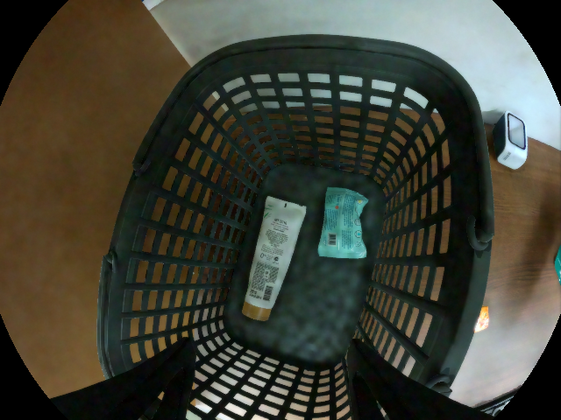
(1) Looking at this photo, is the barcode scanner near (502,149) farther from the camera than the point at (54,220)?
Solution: Yes
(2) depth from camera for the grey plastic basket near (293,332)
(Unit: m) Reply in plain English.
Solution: The grey plastic basket near (293,332) is at a depth of 0.316 metres.
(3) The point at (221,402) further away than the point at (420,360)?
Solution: Yes
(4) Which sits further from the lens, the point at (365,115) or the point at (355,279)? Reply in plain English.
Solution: For the point at (355,279) versus the point at (365,115), the deeper object is the point at (355,279).
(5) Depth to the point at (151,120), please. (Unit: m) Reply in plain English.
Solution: Measured from the camera, the point at (151,120) is 0.280 metres away.
